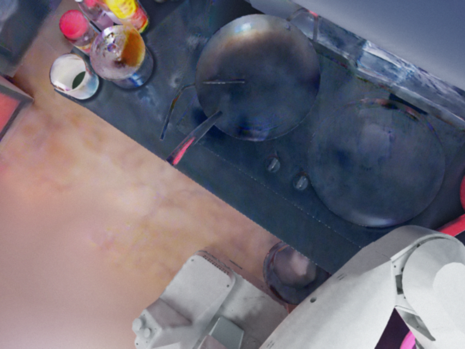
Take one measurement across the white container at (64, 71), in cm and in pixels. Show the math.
Real size ≈ 11.7 cm
Opposite edges: (60, 91), (87, 64)
Size in the image = √((87 − 60)² + (91 − 64)²) = 38 px
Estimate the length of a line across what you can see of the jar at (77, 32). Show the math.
Real size ≈ 8.3 cm
Opposite edges: (69, 41), (89, 22)
Size in the image = √((89 − 69)² + (41 − 22)²) = 28 px
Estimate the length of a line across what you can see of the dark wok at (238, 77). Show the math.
Real size ≈ 32.1 cm
Opposite edges: (223, 25), (257, 141)
Size in the image = √((257 − 223)² + (141 − 25)²) = 121 px
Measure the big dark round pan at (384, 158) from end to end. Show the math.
Real size ≈ 36.1 cm
Opposite edges: (307, 162), (444, 162)
Size in the image = 444 − 307 = 137 px
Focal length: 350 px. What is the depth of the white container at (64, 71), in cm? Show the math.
Depth = focal length × real size ÷ size in the image = 350 × 11.7 ÷ 38 = 107.8 cm
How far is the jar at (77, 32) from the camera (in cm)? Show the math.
Depth = focal length × real size ÷ size in the image = 350 × 8.3 ÷ 28 = 103.8 cm
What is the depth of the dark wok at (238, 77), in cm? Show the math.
Depth = focal length × real size ÷ size in the image = 350 × 32.1 ÷ 121 = 92.9 cm
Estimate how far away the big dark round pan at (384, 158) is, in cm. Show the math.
Depth = focal length × real size ÷ size in the image = 350 × 36.1 ÷ 137 = 92.2 cm
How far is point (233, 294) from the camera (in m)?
1.542
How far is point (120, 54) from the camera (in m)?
1.021
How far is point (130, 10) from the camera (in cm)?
102.5
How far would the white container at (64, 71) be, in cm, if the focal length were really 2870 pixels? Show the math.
Depth = focal length × real size ÷ size in the image = 2870 × 11.7 ÷ 38 = 883.7 cm
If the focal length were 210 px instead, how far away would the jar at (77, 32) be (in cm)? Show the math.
Depth = focal length × real size ÷ size in the image = 210 × 8.3 ÷ 28 = 62.3 cm
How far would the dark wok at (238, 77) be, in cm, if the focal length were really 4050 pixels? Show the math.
Depth = focal length × real size ÷ size in the image = 4050 × 32.1 ÷ 121 = 1074.4 cm
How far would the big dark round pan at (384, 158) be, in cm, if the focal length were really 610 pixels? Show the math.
Depth = focal length × real size ÷ size in the image = 610 × 36.1 ÷ 137 = 160.7 cm
